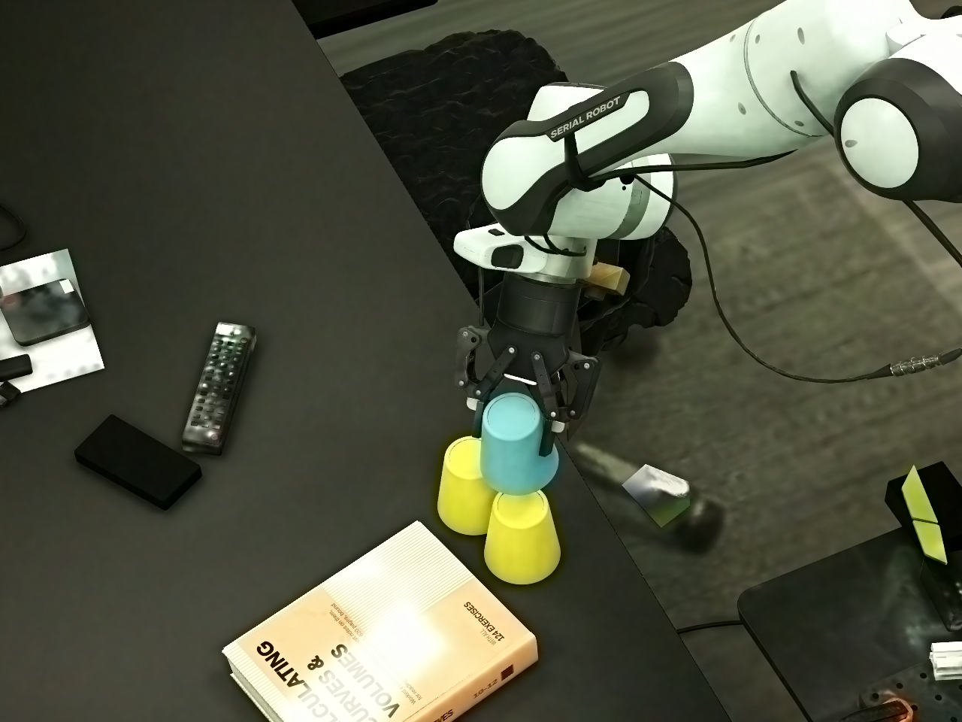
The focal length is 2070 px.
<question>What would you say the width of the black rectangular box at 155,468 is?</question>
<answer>I'd say 6 centimetres.</answer>
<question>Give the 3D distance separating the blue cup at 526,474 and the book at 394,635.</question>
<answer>approx 20 centimetres</answer>
